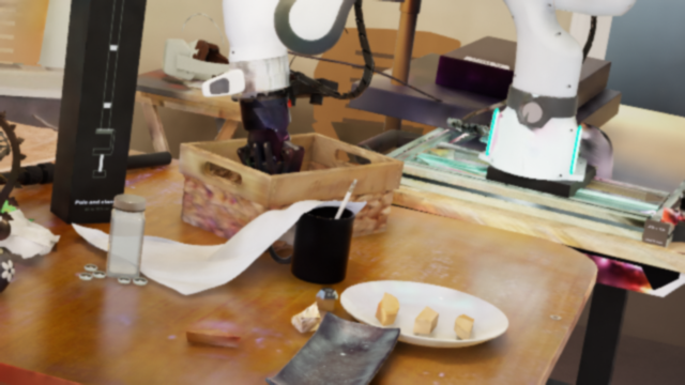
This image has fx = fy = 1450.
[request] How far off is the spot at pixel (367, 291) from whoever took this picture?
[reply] ~1.94 m
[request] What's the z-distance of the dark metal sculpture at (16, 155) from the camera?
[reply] ~1.84 m
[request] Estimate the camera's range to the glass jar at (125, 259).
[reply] ~1.90 m
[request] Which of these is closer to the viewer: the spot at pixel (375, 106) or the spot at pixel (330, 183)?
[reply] The spot at pixel (330, 183)
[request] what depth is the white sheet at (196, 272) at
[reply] ~1.95 m
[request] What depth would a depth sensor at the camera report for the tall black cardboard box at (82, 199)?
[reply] ~2.11 m
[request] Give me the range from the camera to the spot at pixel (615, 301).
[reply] ~3.55 m
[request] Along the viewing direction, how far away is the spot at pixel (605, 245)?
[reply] ~2.38 m
